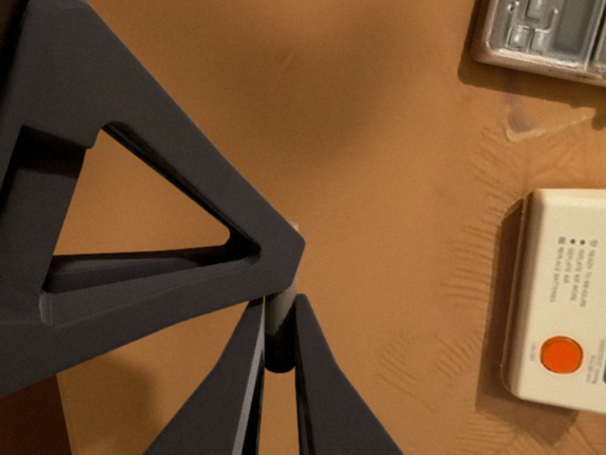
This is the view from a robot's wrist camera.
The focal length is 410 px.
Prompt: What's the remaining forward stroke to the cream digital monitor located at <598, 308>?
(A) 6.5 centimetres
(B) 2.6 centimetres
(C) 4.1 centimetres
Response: (A)

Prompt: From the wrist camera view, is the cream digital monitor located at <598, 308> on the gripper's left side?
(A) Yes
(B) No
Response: (B)

